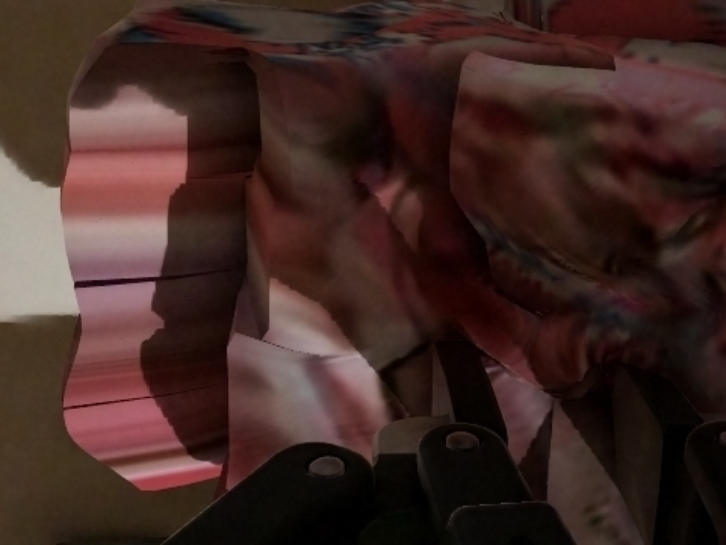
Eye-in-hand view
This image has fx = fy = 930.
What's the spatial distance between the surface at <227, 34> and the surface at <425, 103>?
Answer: 2.0 in
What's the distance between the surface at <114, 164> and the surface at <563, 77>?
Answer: 3.8 in
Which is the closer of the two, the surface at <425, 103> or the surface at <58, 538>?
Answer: the surface at <425, 103>
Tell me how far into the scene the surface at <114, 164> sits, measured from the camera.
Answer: 7.8 in
